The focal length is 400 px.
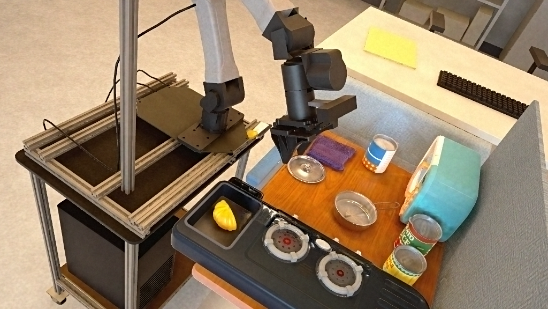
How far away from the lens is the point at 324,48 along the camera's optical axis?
4.822 feet

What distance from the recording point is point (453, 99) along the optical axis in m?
1.41

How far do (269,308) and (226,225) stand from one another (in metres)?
0.17

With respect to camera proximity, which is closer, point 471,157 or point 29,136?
point 471,157

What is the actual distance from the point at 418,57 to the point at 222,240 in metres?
1.25

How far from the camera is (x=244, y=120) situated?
1.11 m

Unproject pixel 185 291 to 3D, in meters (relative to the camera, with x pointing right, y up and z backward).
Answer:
(-0.311, -0.481, -1.406)

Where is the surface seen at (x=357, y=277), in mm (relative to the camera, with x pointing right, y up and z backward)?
(150, -220, -716)

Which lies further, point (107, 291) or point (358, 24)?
point (358, 24)

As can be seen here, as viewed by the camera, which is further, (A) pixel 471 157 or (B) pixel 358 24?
(B) pixel 358 24

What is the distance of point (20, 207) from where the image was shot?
1.50 metres

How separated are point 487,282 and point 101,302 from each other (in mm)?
999

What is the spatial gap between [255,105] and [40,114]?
1117 mm

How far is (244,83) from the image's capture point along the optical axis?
99.91 inches

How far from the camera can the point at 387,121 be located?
1135mm

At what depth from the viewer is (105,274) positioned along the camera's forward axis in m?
1.06

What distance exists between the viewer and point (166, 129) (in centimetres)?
95.0
